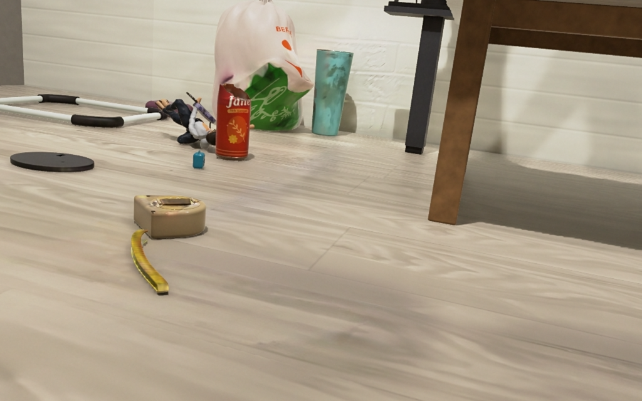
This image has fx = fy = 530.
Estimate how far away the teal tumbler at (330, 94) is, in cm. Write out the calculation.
Physical size ≈ 20.7 cm
Endpoints: (326, 135), (335, 50)
Size in pixels = √((335 − 326)² + (135 − 50)²) = 85 px
Depth = focal length × physical size ÷ size in pixels = 530 × 20.7 ÷ 85 = 129.1 cm
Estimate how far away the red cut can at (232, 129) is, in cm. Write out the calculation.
Physical size ≈ 13.4 cm
Endpoints: (231, 160), (234, 86)
Size in pixels = √((234 − 231)² + (160 − 86)²) = 74 px
Depth = focal length × physical size ÷ size in pixels = 530 × 13.4 ÷ 74 = 96.0 cm
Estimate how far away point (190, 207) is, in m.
0.539
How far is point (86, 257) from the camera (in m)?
0.465
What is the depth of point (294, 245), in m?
0.548
